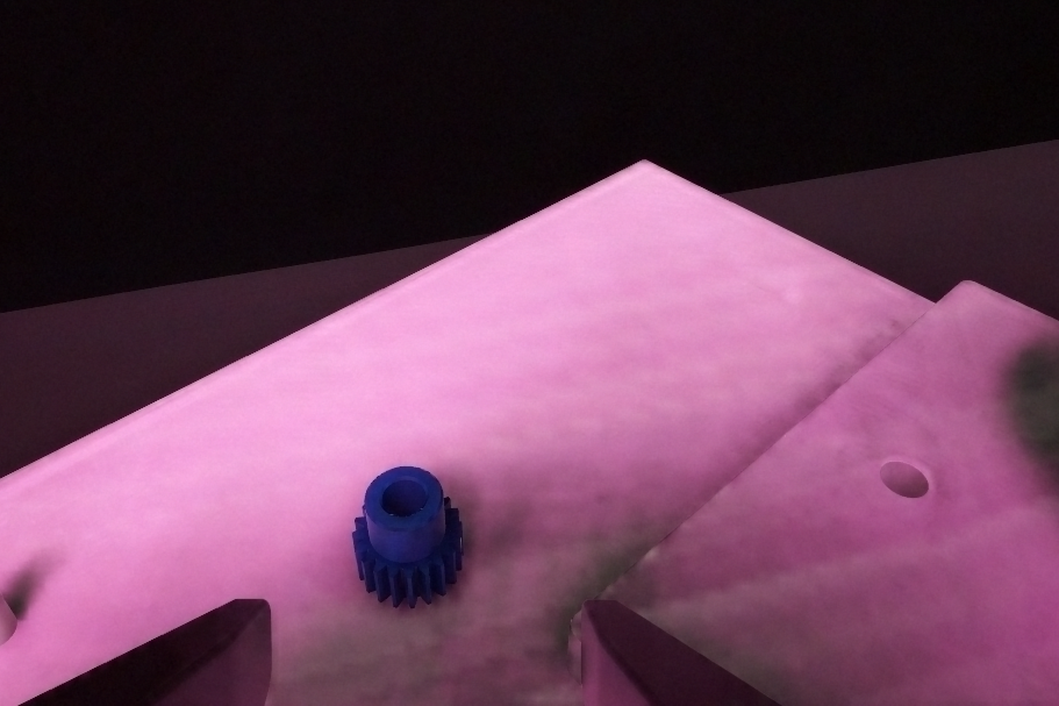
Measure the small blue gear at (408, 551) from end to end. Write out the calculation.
Physical span ≈ 2.7 cm
Edge pixels: (404, 466), (411, 608)
Span in pixels = √((411 − 404)² + (608 − 466)²) = 142 px
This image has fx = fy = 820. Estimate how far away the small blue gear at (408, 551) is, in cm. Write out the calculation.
Distance = focal length × physical span / span in pixels = 820 × 2.7 / 142 = 15.6 cm
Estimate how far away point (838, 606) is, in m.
0.145
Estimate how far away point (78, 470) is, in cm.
18.8
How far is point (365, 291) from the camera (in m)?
0.249
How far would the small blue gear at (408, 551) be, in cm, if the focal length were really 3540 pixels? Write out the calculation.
Distance = focal length × physical span / span in pixels = 3540 × 2.7 / 142 = 67.3 cm
